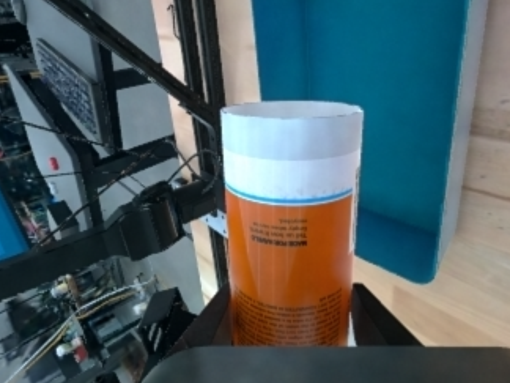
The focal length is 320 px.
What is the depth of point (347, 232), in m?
0.106
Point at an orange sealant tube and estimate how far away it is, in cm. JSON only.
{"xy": [265, 163], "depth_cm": 9.3}
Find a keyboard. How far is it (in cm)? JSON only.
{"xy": [65, 82], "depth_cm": 84.9}
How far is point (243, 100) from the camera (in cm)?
45.4
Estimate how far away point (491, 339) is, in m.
0.300
